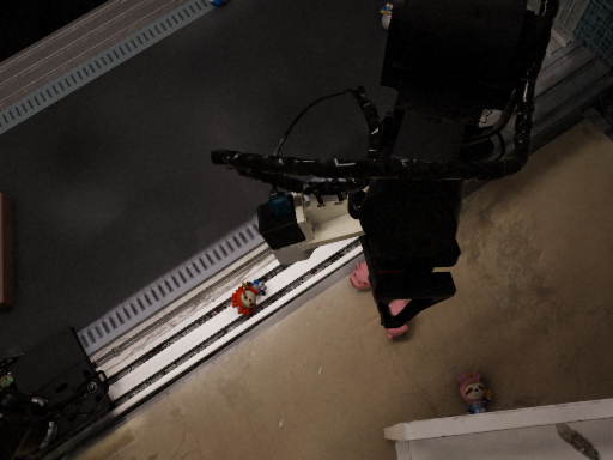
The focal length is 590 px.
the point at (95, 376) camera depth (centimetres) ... 73
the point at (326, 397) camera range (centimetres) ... 74
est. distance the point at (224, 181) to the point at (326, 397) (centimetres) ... 33
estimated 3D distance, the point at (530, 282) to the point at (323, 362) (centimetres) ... 29
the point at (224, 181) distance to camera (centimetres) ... 85
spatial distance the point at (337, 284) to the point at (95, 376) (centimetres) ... 33
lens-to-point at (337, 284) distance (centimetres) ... 79
